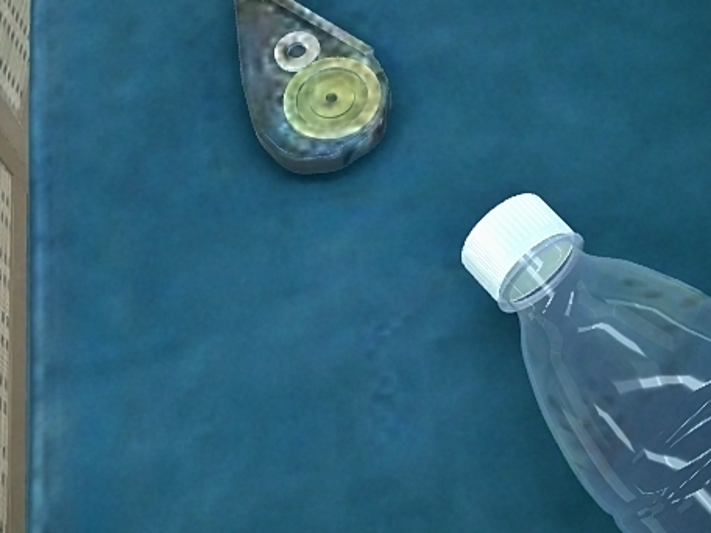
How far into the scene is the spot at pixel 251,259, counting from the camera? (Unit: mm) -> 446 mm
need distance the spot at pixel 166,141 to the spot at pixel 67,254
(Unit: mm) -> 55 mm
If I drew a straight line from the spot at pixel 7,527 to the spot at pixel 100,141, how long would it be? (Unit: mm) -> 685 mm
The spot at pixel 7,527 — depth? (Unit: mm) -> 1079 mm
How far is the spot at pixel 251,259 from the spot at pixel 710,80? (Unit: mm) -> 166 mm
